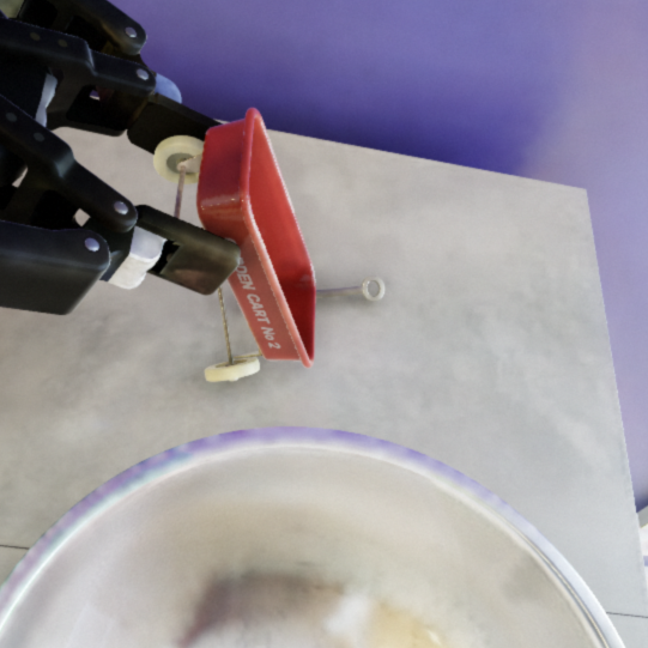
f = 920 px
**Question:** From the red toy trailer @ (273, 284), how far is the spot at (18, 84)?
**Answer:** 102 mm.

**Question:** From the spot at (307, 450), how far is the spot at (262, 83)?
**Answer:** 239 mm.

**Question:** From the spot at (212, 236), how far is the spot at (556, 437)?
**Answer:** 188 mm.

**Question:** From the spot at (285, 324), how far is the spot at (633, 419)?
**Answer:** 534 mm.

